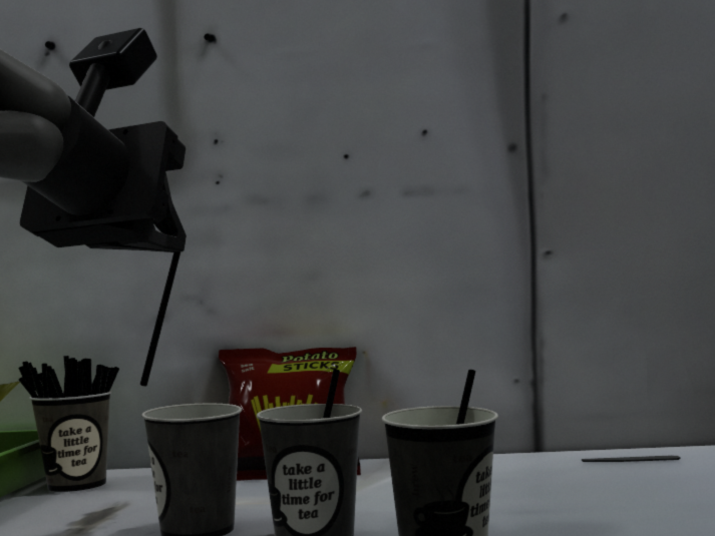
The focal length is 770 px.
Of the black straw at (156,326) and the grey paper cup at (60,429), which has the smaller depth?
black straw

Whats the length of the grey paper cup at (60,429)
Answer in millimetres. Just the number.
89

